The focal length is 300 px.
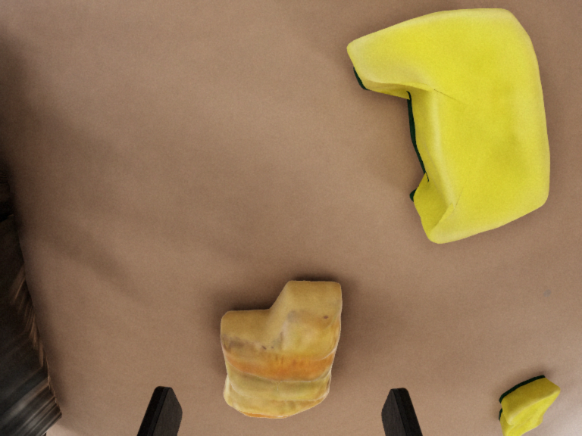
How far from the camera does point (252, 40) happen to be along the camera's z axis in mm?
91

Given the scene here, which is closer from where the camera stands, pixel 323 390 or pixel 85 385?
pixel 323 390

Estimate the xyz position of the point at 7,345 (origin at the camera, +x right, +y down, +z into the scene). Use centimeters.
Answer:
(-16.5, 7.4, 10.4)

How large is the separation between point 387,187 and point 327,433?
7.19 inches

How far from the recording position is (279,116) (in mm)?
102

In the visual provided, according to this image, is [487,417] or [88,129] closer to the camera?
[88,129]

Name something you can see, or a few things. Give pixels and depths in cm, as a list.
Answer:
- yellow block (478,105): 7.3 cm

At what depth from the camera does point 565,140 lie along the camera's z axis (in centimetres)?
9.9

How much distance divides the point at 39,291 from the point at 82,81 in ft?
0.436

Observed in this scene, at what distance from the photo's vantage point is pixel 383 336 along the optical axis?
0.138 m

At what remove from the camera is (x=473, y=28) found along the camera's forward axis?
0.212 ft

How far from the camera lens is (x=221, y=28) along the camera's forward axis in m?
0.089

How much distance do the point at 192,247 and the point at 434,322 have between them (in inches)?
4.92

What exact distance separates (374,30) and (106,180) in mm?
123

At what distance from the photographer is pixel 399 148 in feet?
0.344

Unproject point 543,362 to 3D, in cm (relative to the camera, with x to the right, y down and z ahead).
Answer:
(20.7, 11.9, 15.9)

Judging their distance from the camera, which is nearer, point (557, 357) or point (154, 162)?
point (154, 162)

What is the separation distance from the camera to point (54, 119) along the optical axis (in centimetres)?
10.0
